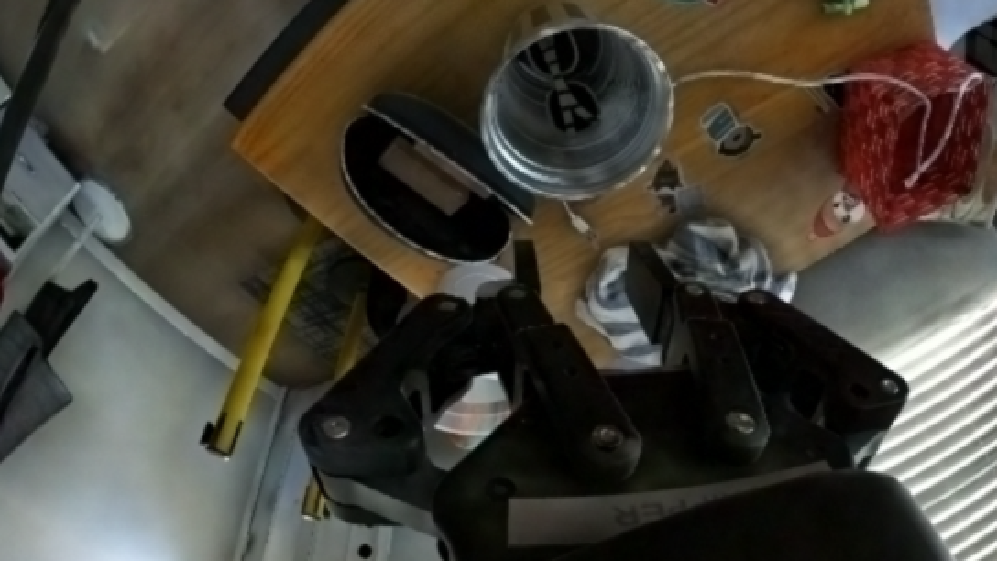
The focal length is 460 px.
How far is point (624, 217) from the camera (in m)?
0.409
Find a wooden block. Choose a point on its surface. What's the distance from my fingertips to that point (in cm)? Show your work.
Where the fingertips would meet: at (579, 263), depth ≈ 16.7 cm
Wooden block: at (411, 173), depth ≈ 35.4 cm
Ahead = object depth − fingertip depth = 35.4 − 16.7 = 18.7 cm
Right of the fingertips ≈ -9.0 cm
Down from the fingertips ≈ -5.7 cm
Distance = √(ahead² + right² + down²) = √(18.7² + (-9.0)² + (-5.7)²) = 21.5 cm
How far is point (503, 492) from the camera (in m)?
0.065
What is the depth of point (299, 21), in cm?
79.1
